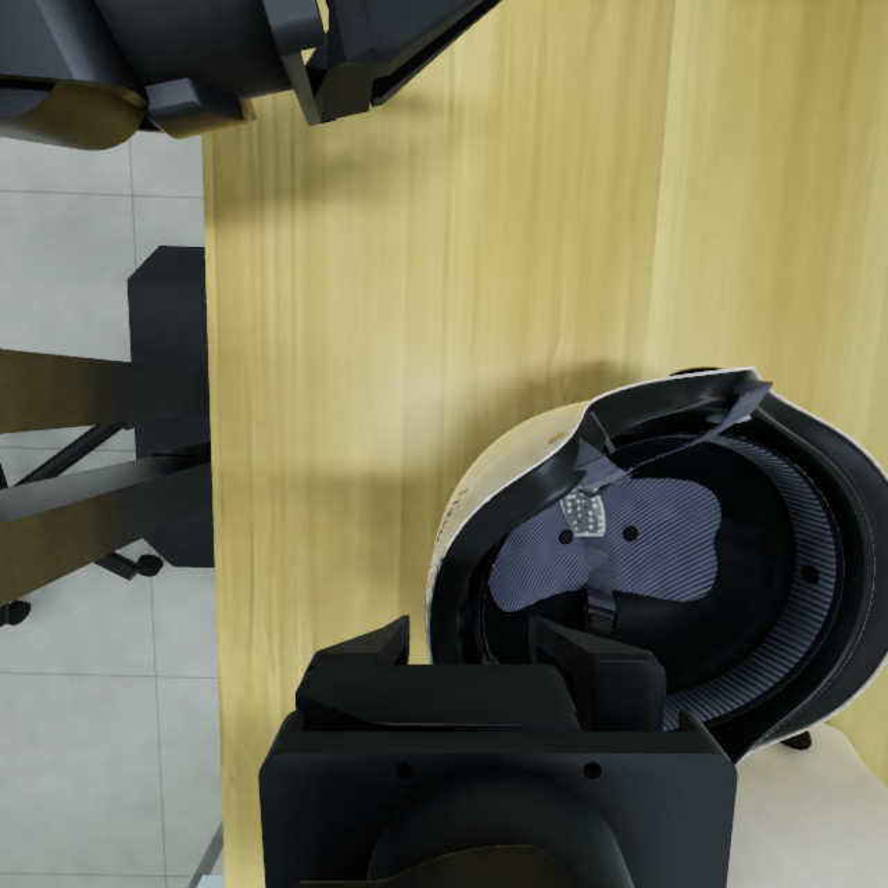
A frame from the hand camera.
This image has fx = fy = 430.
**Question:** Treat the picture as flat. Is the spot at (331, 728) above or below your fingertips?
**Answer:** Below

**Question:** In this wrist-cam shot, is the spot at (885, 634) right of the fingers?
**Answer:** Yes

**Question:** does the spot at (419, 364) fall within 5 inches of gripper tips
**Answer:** No

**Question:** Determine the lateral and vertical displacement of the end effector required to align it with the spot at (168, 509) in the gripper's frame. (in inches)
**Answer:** left by 10.0, up by 0.0

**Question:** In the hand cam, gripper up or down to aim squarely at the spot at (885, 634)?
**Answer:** down

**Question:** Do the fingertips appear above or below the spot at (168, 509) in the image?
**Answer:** Below

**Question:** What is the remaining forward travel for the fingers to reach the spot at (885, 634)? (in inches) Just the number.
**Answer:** 1.3

